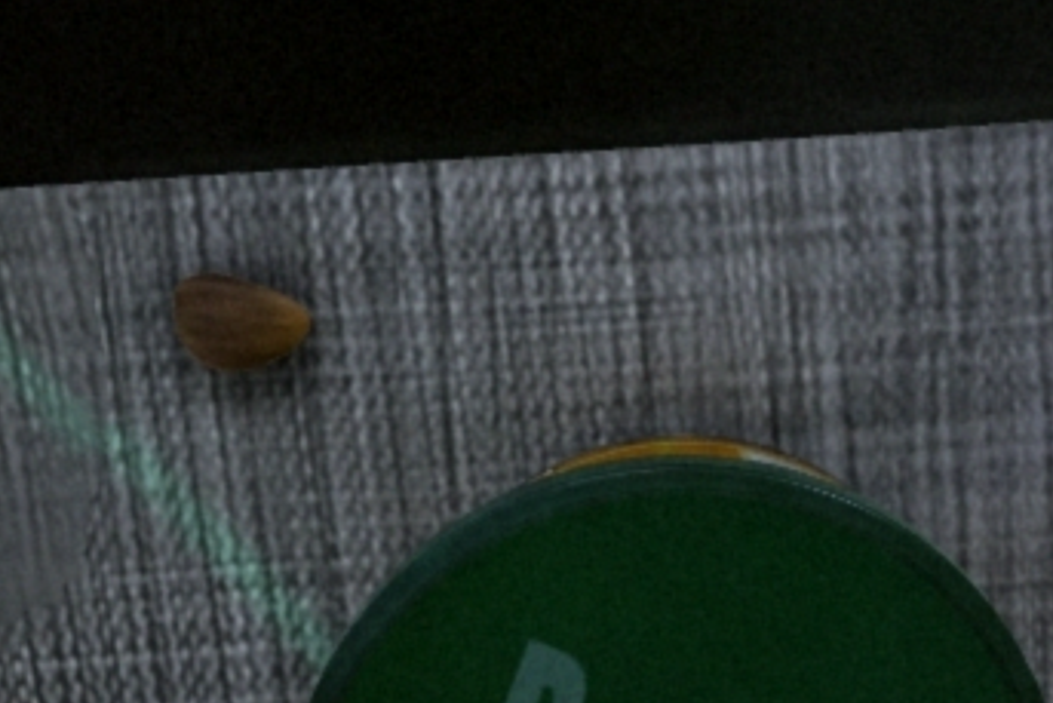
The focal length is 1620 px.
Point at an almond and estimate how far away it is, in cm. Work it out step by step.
Location: (234, 336)
Opposite edges: (175, 322), (310, 322)
Apparent span = 310 - 175 = 135 px
Actual span ≈ 1.9 cm
Distance = focal length · actual span / apparent span = 1620 · 1.9 / 135 = 22.8 cm
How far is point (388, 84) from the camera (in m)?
0.230
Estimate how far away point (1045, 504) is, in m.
0.247
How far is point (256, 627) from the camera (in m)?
0.248
